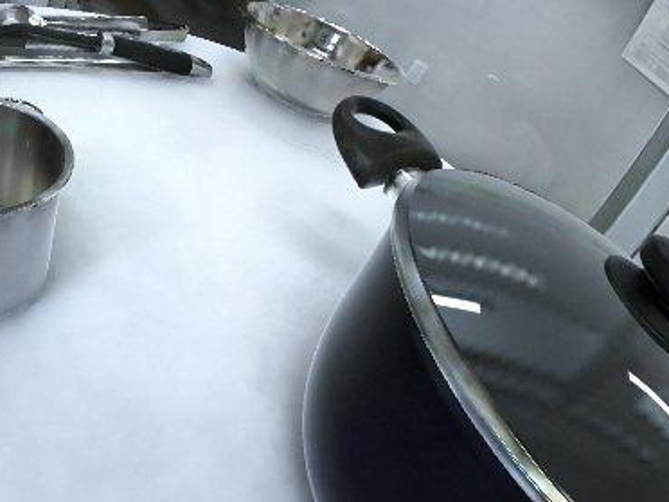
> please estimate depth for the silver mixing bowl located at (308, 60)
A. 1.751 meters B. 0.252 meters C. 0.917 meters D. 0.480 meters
D. 0.480 meters
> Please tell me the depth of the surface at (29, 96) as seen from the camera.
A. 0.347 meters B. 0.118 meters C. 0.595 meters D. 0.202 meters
A. 0.347 meters
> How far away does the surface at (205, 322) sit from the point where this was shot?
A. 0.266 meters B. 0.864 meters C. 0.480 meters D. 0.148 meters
A. 0.266 meters
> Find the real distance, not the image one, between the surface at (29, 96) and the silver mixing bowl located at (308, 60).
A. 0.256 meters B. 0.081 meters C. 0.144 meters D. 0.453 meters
A. 0.256 meters
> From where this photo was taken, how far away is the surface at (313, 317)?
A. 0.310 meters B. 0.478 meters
A. 0.310 meters
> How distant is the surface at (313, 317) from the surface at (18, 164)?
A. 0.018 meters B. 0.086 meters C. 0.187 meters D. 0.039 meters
C. 0.187 meters
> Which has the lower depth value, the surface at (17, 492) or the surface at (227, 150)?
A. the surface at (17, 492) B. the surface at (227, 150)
A. the surface at (17, 492)
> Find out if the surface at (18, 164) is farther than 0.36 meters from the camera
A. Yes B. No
B. No
